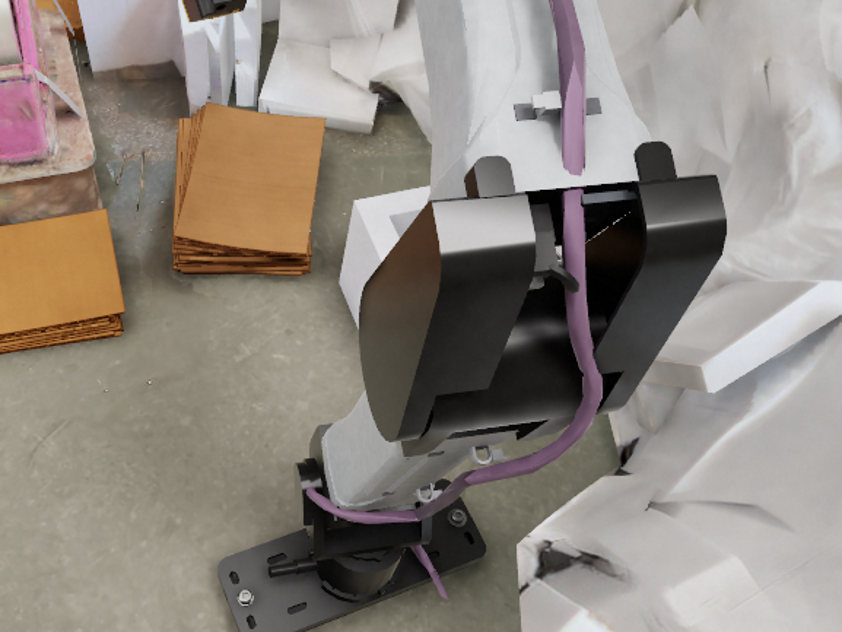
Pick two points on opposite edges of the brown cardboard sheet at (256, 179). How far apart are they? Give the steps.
True size: about 12.0 cm
Edges: (191, 170), (316, 188)
Size in pixels = sqrt((316 - 191)^2 + (188 - 170)^2) = 126 px
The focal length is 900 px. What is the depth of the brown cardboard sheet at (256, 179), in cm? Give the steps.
Depth = focal length * true size / size in pixels = 900 * 12.0 / 126 = 85.7 cm
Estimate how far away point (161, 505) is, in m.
0.719
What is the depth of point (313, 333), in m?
0.814
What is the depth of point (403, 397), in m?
0.315
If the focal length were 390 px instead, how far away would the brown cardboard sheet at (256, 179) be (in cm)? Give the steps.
Depth = focal length * true size / size in pixels = 390 * 12.0 / 126 = 37.1 cm
